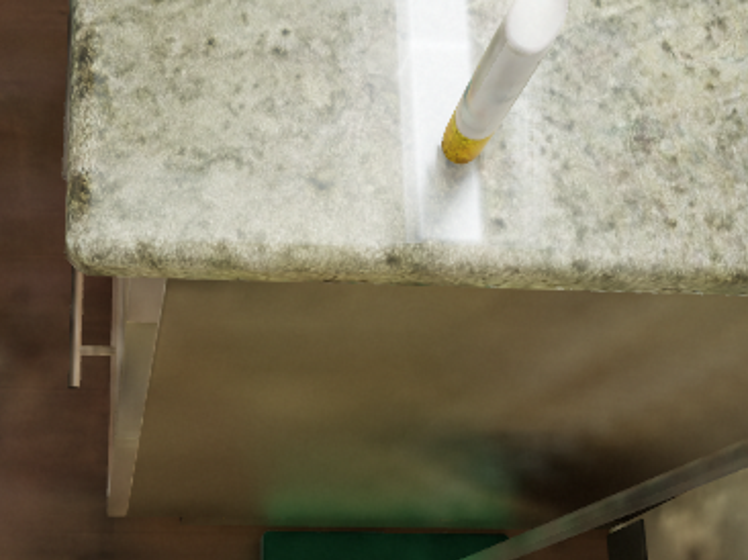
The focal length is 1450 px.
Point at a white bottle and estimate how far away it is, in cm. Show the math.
Position in the image: (540, 25)
Opposite edges: (485, 51), (531, 77)
Size in the image = sqrt((531 - 485)**2 + (77 - 51)**2) = 53 px
Physical size ~ 2.3 cm
Distance = focal length * physical size / size in the image = 1450 * 2.3 / 53 = 62.9 cm
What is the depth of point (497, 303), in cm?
82.0
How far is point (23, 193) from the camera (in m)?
1.58
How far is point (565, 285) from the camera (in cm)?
71.4
